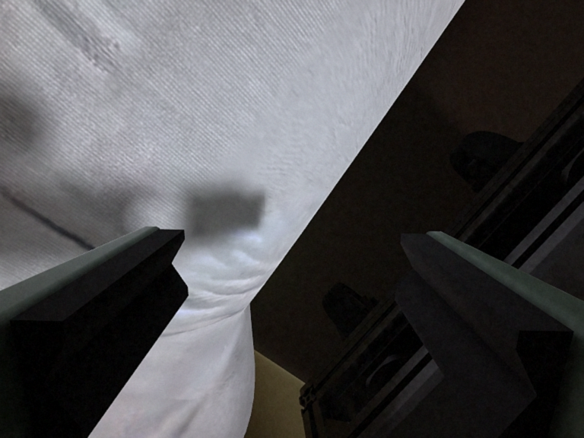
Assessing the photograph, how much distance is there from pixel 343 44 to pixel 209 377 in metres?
0.220

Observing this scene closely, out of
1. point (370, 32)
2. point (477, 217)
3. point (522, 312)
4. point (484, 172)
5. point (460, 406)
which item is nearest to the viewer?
point (522, 312)

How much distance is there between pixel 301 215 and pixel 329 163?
38 mm

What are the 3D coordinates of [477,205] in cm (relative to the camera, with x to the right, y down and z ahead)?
(21.3, -1.5, 35.9)

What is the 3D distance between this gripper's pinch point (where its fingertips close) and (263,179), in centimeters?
6.9

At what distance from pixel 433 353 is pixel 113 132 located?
0.465ft

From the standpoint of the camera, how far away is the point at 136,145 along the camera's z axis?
5.35 inches

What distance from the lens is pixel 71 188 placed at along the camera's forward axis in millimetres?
137

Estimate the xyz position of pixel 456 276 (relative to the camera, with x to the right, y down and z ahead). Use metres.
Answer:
(0.032, 0.011, 0.061)

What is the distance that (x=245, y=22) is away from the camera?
12.9 centimetres

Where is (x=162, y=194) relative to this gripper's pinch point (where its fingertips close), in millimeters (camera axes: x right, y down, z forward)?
(-60, -24, 43)

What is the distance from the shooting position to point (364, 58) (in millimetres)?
157

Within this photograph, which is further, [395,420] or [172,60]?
[395,420]

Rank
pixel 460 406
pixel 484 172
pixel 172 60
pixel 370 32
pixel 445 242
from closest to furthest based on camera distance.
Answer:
pixel 445 242, pixel 172 60, pixel 370 32, pixel 460 406, pixel 484 172

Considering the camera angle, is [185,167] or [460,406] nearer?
[185,167]

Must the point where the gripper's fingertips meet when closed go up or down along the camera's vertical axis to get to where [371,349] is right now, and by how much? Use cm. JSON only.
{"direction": "down", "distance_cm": 13.7}

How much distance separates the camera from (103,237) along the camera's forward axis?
14.5 cm

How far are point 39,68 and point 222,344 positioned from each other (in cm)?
19.3

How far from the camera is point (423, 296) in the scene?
0.081 metres

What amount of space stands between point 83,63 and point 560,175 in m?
0.467

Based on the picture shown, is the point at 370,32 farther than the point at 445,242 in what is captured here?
Yes

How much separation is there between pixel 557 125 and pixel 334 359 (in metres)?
0.369

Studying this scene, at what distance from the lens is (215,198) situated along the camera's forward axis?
0.153 meters

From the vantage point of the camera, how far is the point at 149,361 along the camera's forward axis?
0.588 ft

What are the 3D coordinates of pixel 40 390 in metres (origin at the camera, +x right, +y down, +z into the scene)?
(-0.037, 0.025, 0.046)

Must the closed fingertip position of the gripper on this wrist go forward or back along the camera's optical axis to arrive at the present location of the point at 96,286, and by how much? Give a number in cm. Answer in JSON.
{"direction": "back", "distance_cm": 4.7}

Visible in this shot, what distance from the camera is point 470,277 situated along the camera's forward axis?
0.199 feet
